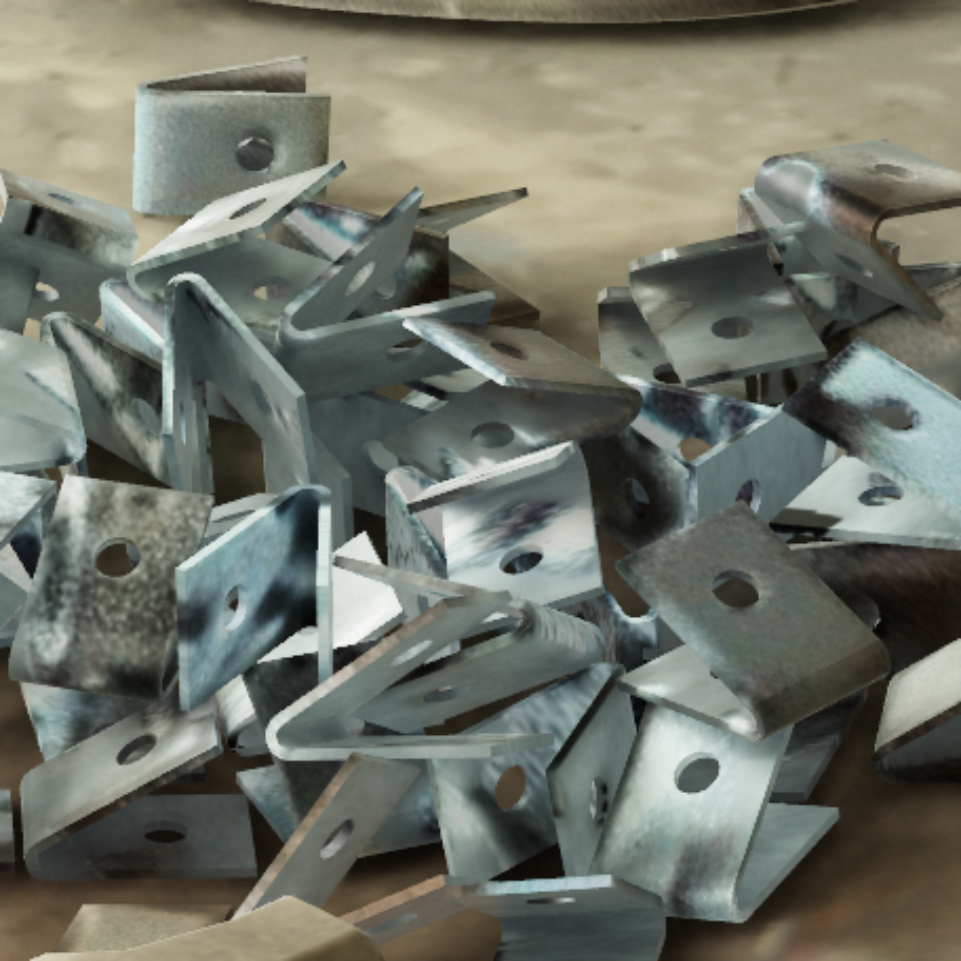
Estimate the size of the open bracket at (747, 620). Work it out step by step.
True span ≈ 4.1 cm
Edges: (617, 686), (823, 583)
Span in pixels = √((823 − 617)² + (686 − 583)²) = 230 px
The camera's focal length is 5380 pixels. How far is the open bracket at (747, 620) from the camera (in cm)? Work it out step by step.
Depth = focal length × true span / span in pixels = 5380 × 4.1 / 230 = 95.9 cm
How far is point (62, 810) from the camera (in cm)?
98.0
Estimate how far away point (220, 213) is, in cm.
109.5
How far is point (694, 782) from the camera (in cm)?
97.8
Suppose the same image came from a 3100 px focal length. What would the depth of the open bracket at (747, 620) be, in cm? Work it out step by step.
Depth = focal length × true span / span in pixels = 3100 × 4.1 / 230 = 55.3 cm
